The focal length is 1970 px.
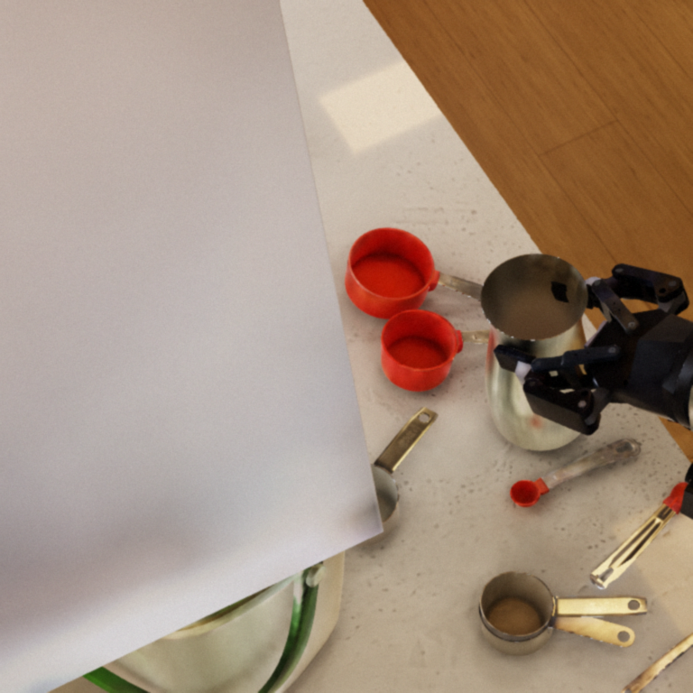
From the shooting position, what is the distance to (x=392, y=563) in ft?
5.036

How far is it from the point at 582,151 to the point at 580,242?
17.0cm

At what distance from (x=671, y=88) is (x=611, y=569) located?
1.594 m

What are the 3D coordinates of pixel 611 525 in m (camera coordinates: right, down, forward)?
(0.207, 0.140, 1.533)

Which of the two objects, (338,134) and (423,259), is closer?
(423,259)

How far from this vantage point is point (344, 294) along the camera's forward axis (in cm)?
168.7

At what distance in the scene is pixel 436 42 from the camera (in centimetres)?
308.1

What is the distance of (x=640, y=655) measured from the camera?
4.818 ft

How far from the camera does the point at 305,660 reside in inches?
57.93

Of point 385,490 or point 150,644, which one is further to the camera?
point 385,490

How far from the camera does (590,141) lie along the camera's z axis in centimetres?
293.5

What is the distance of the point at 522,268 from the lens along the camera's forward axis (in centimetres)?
149.2

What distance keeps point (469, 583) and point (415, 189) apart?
39.4cm

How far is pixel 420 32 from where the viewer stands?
3.096 meters

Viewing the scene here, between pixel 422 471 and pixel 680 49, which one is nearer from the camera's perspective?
pixel 422 471

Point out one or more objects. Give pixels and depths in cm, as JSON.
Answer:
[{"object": "larger red measuring cup", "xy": [374, 274], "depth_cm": 167.9}, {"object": "small steel measuring cup", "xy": [583, 630], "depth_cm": 145.2}, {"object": "smallest steel measuring cup", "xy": [515, 592], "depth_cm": 149.6}, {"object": "smaller red measuring cup", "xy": [412, 335], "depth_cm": 164.5}, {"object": "measuring spoon", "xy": [538, 488], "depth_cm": 154.5}]

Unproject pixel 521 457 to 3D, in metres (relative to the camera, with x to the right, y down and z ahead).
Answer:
(0.140, 0.089, 1.577)

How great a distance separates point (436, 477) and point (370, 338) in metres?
0.149
